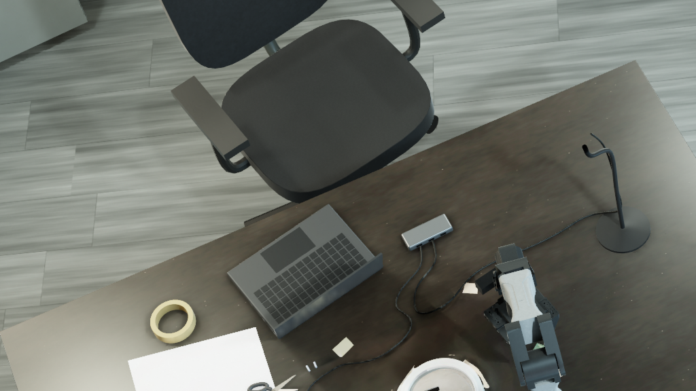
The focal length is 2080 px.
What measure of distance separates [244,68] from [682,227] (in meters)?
1.856

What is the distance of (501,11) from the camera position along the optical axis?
5964 millimetres

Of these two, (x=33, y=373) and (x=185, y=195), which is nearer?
(x=33, y=373)

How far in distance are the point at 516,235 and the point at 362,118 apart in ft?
2.451

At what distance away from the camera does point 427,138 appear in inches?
226.78

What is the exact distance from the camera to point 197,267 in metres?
4.756

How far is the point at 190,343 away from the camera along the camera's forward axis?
4.643 metres

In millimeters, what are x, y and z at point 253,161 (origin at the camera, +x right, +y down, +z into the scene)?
(-237, -86, 5227)

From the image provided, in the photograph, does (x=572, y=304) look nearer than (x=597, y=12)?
Yes

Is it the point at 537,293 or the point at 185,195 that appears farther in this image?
the point at 185,195

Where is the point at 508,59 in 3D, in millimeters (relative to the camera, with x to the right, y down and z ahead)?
(453, -384, 5860)

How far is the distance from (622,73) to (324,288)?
867 mm

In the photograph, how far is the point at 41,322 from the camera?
4.757 metres

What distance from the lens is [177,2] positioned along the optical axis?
510.2cm

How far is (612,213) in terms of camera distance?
4605mm

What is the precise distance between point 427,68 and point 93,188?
1.005 metres

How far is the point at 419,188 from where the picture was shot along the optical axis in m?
4.757
